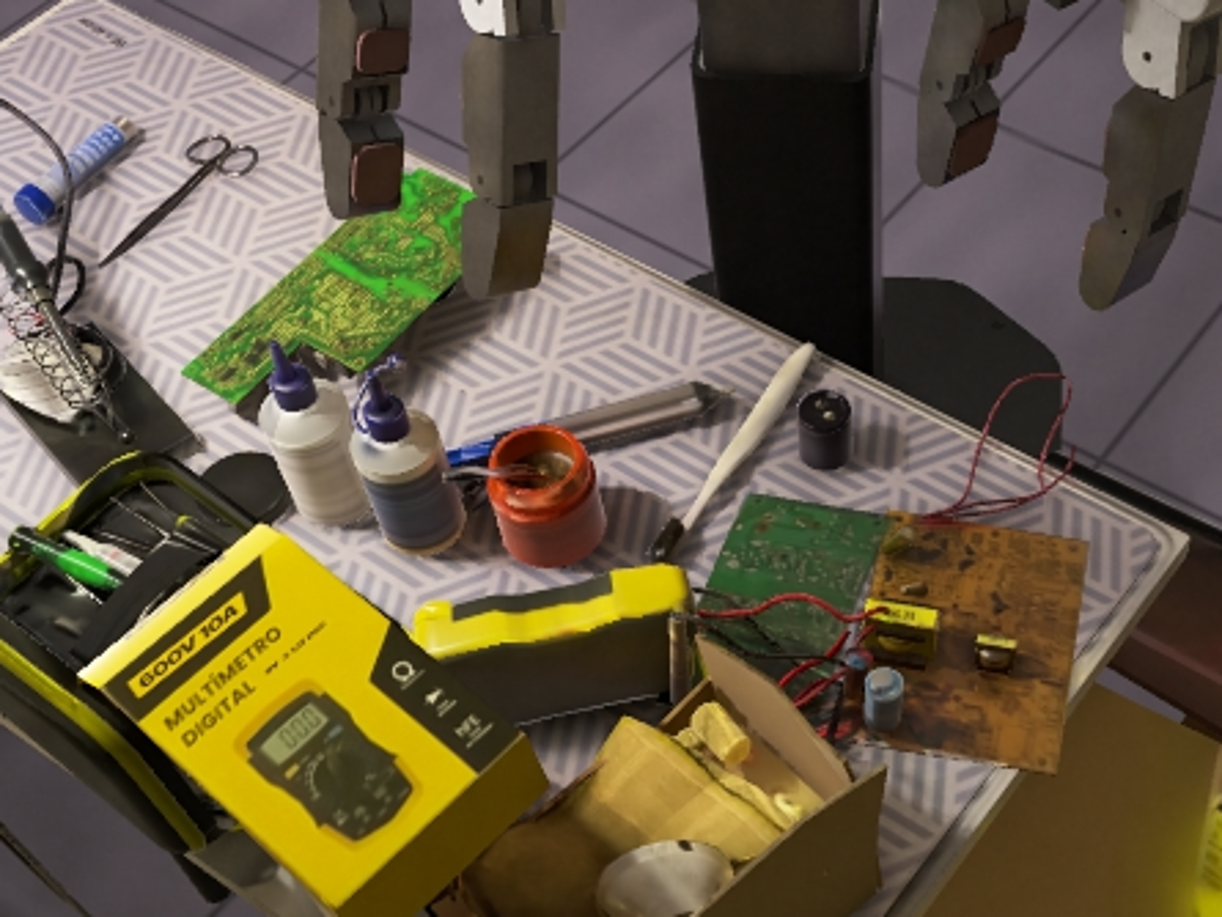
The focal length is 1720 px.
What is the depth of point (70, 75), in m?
1.32
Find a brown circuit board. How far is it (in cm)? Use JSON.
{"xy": [1006, 657], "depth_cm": 97.2}
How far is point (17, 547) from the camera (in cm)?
102.0
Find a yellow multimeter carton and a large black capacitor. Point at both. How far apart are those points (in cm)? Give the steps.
Yellow multimeter carton: at (229, 657), depth ≈ 78.3 cm
Large black capacitor: at (825, 437), depth ≈ 104.7 cm
Difference across the image ≈ 30.2 cm
Depth difference = 104.7 - 78.3 = 26.4 cm
Total distance = √(difference across the image² + depth difference²) = √(30.2² + 26.4²) = 40.1 cm
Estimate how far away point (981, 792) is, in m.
0.95
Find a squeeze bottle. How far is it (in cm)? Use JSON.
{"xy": [421, 503], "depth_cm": 100.6}
